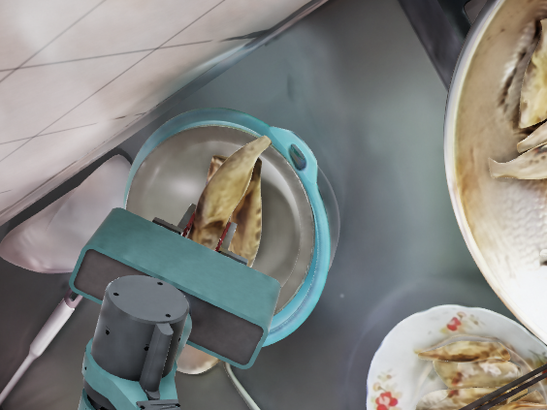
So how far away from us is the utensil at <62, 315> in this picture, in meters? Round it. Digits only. 1.31
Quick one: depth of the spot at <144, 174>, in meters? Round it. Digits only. 1.10
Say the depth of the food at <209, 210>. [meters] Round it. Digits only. 1.02
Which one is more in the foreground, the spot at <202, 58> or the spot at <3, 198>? spot at <202, 58>
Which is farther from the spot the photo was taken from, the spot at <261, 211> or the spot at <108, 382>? spot at <261, 211>
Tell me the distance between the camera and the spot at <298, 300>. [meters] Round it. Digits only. 1.11
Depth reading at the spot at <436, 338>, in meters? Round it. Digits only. 1.06
